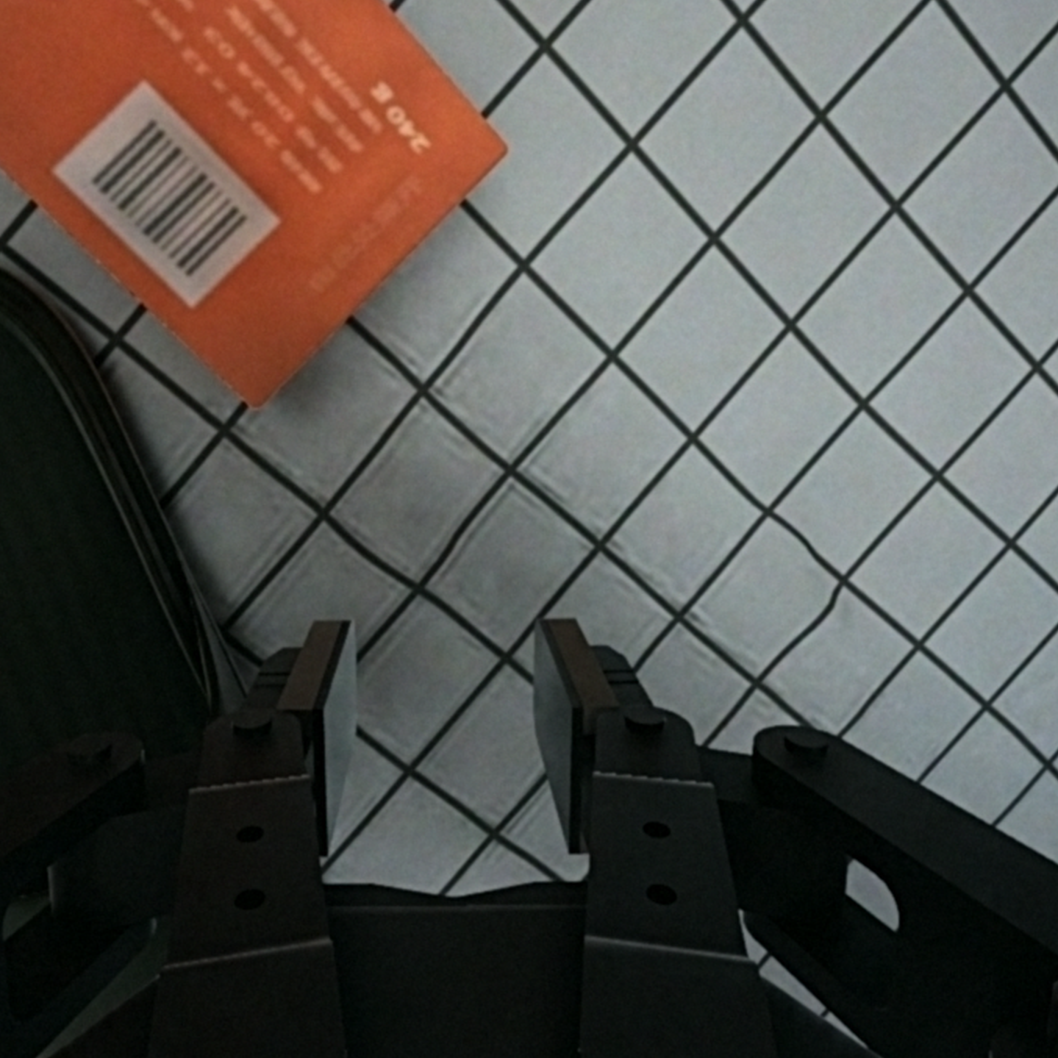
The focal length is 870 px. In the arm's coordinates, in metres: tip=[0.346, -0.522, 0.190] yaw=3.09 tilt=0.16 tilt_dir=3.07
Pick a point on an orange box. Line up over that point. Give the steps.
Orange box: pixel (72, 39)
Spot straight below the gripper: (381, 522)
Error right in the picture ≈ -0.066 m
Error up in the picture ≈ 0.119 m
Picture right, in the arm's axes = (cos(yaw), sin(yaw)) = (cos(3.09), sin(3.09)) = (-0.999, 0.052)
Picture up, in the arm's axes = (-sin(yaw), cos(yaw)) = (-0.052, -0.999)
Move = error right · picture right + error up · picture up = -0.066 · (-0.999, 0.052) + 0.119 · (-0.052, -0.999) = (0.060, -0.122) m
Goal = tip + move = (0.346, -0.522) + (0.060, -0.122) = (0.406, -0.644) m
Distance to move = √(0.060² + (-0.122)²) = 0.136 m
Already lined up (within 0.02 m)? 0.136 ≥ 0.02, so no
